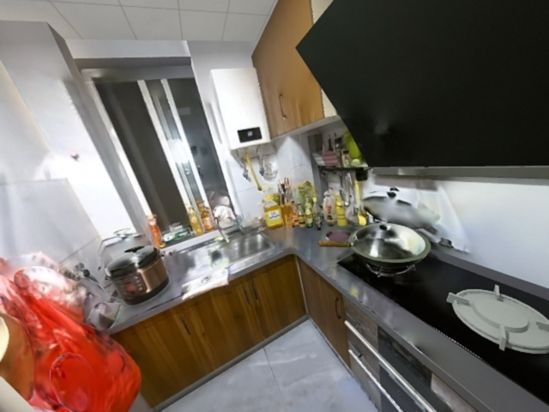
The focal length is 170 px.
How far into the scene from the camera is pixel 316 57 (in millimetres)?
828

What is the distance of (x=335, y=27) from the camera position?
0.677 metres

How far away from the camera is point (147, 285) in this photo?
109.1 cm

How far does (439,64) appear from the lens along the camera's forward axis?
0.576 metres

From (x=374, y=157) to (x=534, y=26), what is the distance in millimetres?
693

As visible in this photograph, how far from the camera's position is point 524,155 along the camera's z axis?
610 millimetres

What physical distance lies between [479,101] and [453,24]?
0.856 ft

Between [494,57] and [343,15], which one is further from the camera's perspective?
[343,15]

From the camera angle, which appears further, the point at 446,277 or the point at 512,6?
the point at 446,277

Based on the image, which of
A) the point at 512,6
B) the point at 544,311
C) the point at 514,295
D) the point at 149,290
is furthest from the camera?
the point at 149,290

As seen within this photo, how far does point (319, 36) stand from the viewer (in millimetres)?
740

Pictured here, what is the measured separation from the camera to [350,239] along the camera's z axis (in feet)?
3.311

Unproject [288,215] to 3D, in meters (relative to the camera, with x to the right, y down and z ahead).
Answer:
(0.139, 0.088, 1.712)

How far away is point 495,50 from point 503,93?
5.43 inches

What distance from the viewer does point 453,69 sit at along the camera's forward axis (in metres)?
0.565

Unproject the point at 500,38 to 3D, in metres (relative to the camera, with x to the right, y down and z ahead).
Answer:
(0.594, -0.441, 0.460)

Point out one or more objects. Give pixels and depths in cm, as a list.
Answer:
- wok [371,259]: 83.2 cm
- cookware [400,247]: 79.6 cm
- pressure cooker [134,284]: 104.9 cm

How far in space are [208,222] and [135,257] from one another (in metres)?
0.648
